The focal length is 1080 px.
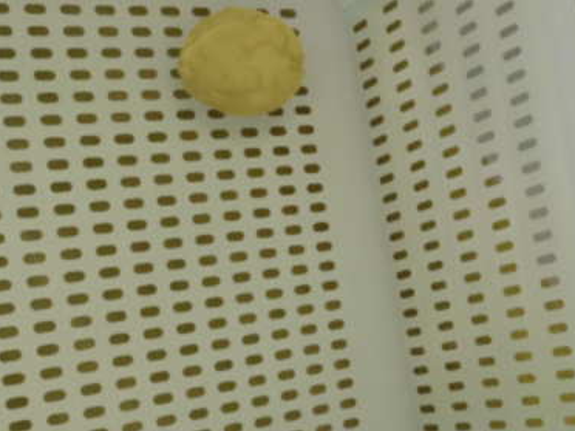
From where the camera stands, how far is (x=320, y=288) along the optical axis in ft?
1.351

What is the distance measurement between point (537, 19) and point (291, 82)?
0.088 metres

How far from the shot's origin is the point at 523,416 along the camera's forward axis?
0.380 metres

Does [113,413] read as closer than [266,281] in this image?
Yes

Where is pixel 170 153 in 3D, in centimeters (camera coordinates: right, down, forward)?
(-4.1, -2.2, 39.0)

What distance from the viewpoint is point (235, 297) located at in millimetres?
395

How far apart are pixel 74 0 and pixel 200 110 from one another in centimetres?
5.7

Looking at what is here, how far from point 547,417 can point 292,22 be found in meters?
0.178

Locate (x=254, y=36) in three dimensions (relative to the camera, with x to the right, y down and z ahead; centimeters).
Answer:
(-1.1, -6.1, 36.9)

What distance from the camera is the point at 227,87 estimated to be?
371 mm

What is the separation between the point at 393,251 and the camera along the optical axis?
0.423 m

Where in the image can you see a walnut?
[223,44]

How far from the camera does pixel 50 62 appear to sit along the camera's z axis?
1.228 ft

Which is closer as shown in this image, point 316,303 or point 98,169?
point 98,169

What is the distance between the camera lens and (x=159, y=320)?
38.0 cm

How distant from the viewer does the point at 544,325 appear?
368mm

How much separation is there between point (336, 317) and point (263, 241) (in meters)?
0.041
